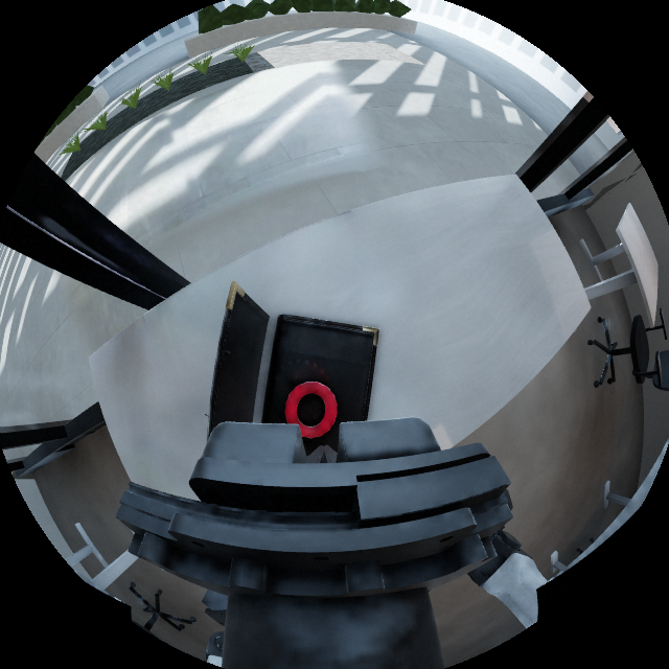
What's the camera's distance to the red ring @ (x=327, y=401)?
That's 32.7 cm.
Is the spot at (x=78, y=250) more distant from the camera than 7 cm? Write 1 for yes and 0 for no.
1
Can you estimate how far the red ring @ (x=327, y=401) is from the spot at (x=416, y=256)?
Just about 28.2 cm.
